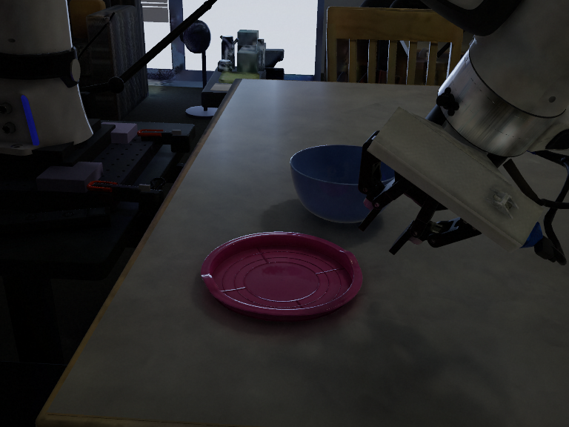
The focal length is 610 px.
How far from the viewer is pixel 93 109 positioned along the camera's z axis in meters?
1.25

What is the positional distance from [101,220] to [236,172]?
23.5 cm

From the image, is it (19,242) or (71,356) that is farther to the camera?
(71,356)

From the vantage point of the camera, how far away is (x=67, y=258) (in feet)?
2.48

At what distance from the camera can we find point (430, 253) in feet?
2.42

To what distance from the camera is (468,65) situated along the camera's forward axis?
460mm

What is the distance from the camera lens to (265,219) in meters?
0.81

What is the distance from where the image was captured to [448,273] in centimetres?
69.6

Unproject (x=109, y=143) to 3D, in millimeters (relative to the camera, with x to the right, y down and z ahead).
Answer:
(-306, -122, 1061)

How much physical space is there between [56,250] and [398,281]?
0.43 metres

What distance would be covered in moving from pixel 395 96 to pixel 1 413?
1078 mm

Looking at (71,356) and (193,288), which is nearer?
(193,288)

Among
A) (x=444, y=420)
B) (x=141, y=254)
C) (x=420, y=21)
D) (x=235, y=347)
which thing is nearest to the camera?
(x=444, y=420)

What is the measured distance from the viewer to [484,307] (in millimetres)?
634

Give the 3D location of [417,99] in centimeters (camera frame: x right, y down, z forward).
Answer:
(30.8, -26.3, 140.7)

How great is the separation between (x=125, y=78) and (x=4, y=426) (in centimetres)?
72.3

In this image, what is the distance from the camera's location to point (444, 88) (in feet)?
1.61
